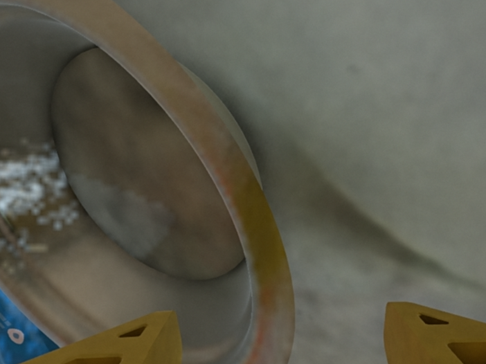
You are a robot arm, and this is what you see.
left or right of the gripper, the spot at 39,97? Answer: Left
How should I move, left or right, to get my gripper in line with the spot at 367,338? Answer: Right
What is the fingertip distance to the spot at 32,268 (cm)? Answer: Approx. 11.5 cm
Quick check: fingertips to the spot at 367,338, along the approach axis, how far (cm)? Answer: Approx. 2.6 cm
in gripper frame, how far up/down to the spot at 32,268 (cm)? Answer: Down: 2.8 cm
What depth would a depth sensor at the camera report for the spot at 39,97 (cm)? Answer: Approx. 14.0 cm
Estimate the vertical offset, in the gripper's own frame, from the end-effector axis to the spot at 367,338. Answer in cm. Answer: Down: 3.5 cm
